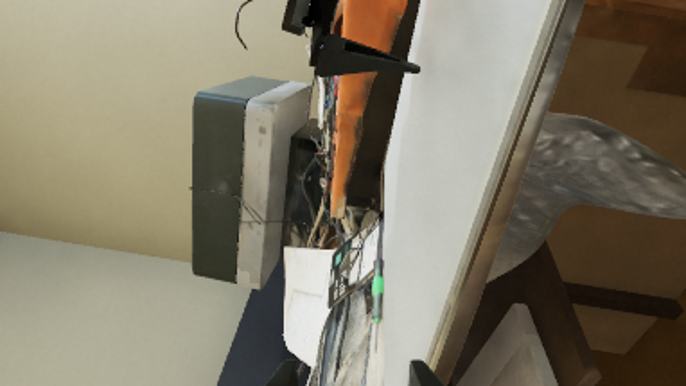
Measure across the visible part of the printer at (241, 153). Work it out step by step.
True size ≈ 52.6 cm
Edges: (214, 279), (258, 77)
Size in pixels = √((258 - 214)² + (279 - 77)²) = 207 px
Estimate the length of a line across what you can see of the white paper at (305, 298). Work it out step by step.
True size ≈ 20.9 cm
Edges: (301, 359), (309, 249)
Size in pixels = √((309 - 301)² + (359 - 249)²) = 110 px
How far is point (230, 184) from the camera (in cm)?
92.6
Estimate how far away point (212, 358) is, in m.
1.783
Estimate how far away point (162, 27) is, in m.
1.464
